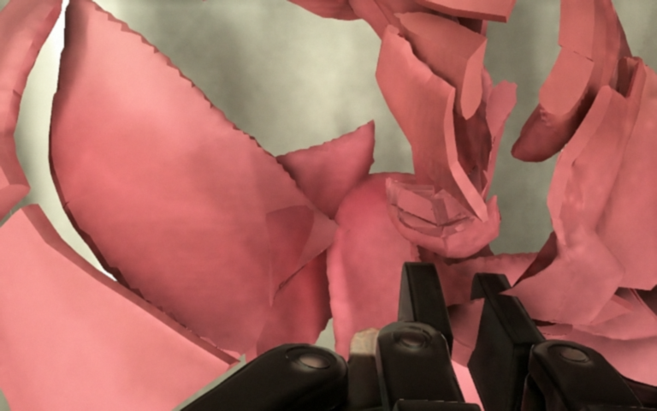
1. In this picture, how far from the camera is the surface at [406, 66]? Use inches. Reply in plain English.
That's 5.4 inches.
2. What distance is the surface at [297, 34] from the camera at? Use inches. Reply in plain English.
Roughly 10.4 inches.
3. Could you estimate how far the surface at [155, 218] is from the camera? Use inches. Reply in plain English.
About 7.4 inches.
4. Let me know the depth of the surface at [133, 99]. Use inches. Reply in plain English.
Approximately 7.6 inches.
